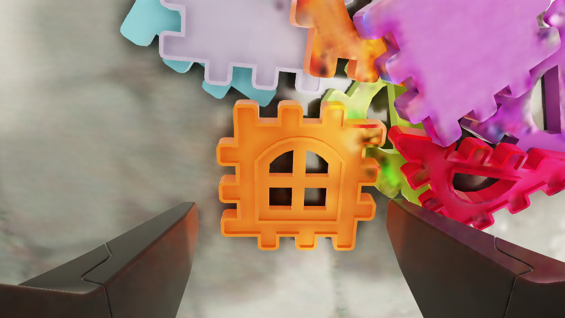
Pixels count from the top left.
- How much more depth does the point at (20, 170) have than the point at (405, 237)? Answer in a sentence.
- From the camera, the point at (20, 170) is more distant than the point at (405, 237) by 2.0 cm.
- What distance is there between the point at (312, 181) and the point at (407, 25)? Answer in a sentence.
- Between the point at (312, 181) and the point at (407, 25), the distance is 5.5 cm.
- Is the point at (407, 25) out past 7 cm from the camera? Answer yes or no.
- yes
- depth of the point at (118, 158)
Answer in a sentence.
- The depth of the point at (118, 158) is 12.0 cm.
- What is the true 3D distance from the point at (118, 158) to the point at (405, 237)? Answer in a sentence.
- The distance of the point at (118, 158) from the point at (405, 237) is about 9.6 cm.
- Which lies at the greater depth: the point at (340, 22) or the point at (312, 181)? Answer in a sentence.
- Measured from the camera, the farther of the point at (340, 22) and the point at (312, 181) is the point at (312, 181).
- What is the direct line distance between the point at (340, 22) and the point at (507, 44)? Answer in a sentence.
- The actual distance between the point at (340, 22) and the point at (507, 44) is close to 5.0 cm.
